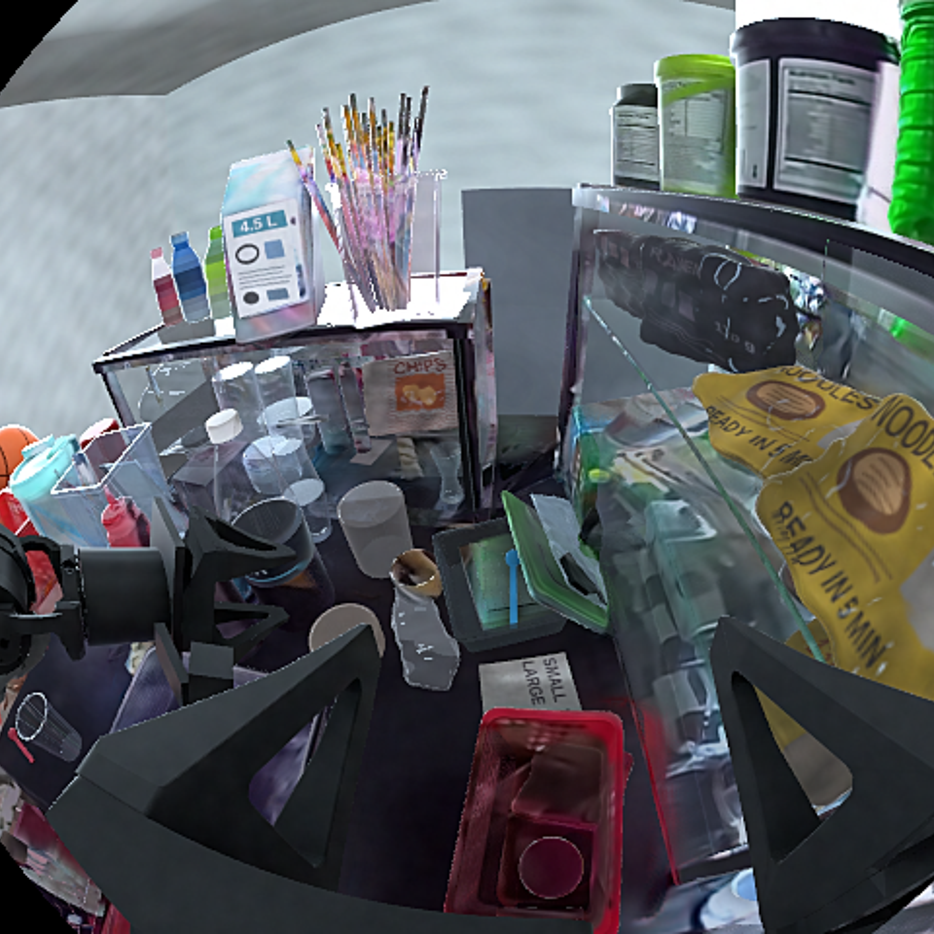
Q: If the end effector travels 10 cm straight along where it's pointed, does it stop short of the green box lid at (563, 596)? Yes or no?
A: Yes
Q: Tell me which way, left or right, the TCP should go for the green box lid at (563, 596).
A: right
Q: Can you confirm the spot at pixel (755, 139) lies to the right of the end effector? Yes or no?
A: Yes
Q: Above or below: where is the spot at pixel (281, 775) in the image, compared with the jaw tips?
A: Below
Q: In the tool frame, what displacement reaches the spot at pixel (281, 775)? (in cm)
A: 23.1 to the left, then 28.3 down, then 8.9 forward
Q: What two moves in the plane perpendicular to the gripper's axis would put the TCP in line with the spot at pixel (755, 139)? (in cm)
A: 13.1 to the right, then 19.5 up
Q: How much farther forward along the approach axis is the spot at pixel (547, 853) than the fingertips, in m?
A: 0.052
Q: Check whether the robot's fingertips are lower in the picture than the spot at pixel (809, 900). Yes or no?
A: No
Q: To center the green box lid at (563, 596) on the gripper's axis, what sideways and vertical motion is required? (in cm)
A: 2.4 to the right, then 18.9 down
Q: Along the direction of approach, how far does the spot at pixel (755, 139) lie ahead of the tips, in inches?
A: 6.9
